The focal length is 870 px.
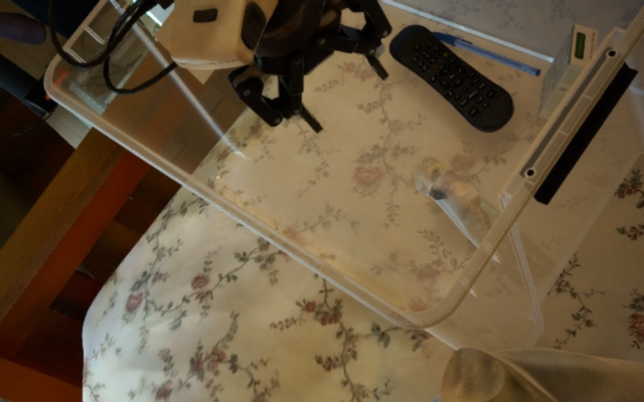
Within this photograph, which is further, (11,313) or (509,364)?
(11,313)

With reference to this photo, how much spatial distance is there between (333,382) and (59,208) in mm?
435

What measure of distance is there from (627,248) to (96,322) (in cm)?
69.0

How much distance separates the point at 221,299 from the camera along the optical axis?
1025 mm

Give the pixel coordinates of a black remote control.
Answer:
(433, 61)

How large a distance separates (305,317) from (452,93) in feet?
0.98

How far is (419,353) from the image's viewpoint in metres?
0.89

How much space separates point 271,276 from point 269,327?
61 mm

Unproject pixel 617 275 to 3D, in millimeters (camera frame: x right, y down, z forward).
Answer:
(286, 73, 845)

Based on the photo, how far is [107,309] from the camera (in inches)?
45.84

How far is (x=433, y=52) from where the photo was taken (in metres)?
1.01

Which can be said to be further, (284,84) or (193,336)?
(193,336)

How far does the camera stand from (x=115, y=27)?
761mm

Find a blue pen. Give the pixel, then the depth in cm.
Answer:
(513,62), 98.3 cm

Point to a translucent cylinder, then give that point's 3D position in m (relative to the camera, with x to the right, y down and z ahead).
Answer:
[471, 214], at (0.153, 0.014, 0.893)

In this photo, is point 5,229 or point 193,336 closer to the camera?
point 193,336

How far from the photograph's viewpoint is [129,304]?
1.12m

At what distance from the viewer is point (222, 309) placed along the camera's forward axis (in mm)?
1018

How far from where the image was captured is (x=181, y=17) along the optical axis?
642mm

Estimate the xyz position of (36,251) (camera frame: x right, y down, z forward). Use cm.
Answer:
(-35.7, 6.4, 109.5)
